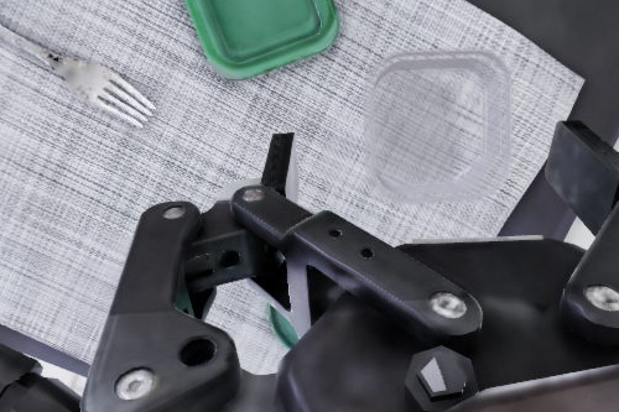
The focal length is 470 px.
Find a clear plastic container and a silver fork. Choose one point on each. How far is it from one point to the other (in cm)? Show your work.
Clear plastic container: at (421, 139), depth ≈ 31.5 cm
Silver fork: at (97, 79), depth ≈ 29.6 cm
Difference across the image ≈ 21.2 cm
Depth difference = 31.5 − 29.6 = 1.9 cm
Total distance = √(difference across the image² + depth difference²) = √(21.2² + 1.9²) = 21.3 cm
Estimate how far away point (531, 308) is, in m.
0.084
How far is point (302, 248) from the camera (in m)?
0.094
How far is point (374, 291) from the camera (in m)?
0.081
